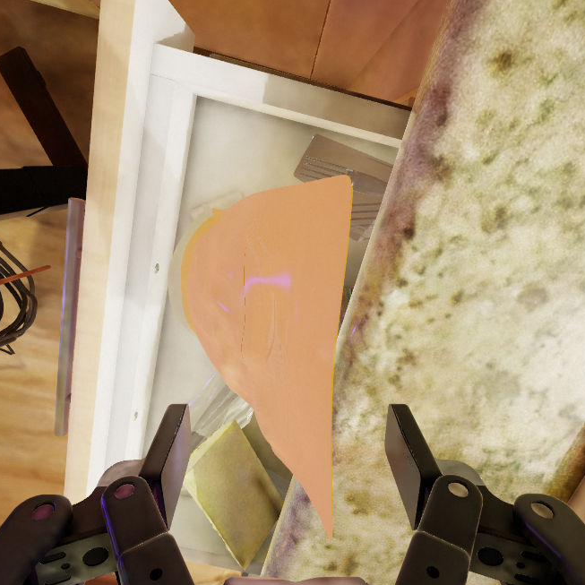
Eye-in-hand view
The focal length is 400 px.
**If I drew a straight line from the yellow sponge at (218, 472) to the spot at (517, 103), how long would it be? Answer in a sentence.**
That's roughly 0.331 m.

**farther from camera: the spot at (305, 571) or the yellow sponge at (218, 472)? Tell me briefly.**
Probably the yellow sponge at (218, 472).

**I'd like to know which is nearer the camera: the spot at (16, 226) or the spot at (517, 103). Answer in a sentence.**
The closer one is the spot at (517, 103).

